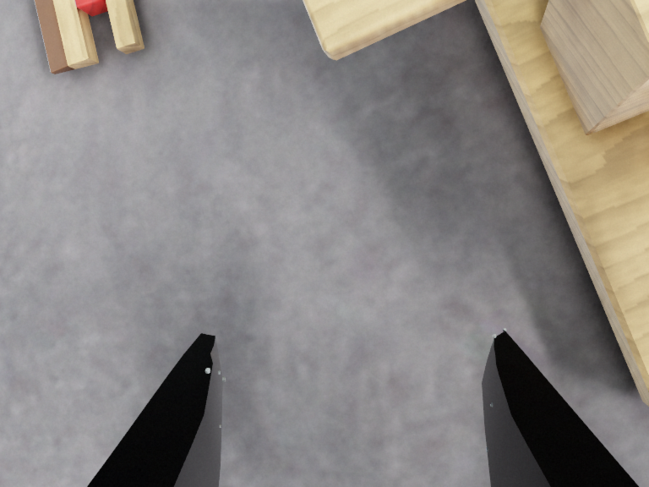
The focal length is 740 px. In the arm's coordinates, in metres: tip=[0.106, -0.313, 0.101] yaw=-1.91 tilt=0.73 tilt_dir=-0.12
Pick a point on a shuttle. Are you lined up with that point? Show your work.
Shuttle: pixel (75, 48)
Spot straight below the gripper: (389, 331)
Gap right in the picture: about -0.068 m
Gap up in the picture: about 0.062 m
Picture right, in the arm's axes = (cos(yaw), sin(yaw)) = (cos(-1.91), sin(-1.91)) = (-0.333, -0.943)
Picture up, in the arm's axes = (-sin(yaw), cos(yaw)) = (0.943, -0.333)
Move = gap right * picture right + gap up * picture up = -0.068 * (-0.333, -0.943) + 0.062 * (0.943, -0.333) = (0.081, 0.043) m
Target = tip + move = (0.106, -0.313) + (0.081, 0.043) = (0.187, -0.270) m
Distance to move = sqrt(0.081^2 + 0.043^2) = 0.092 m
Lined up (within 0.02 m)? 0.092 >= 0.02, so no
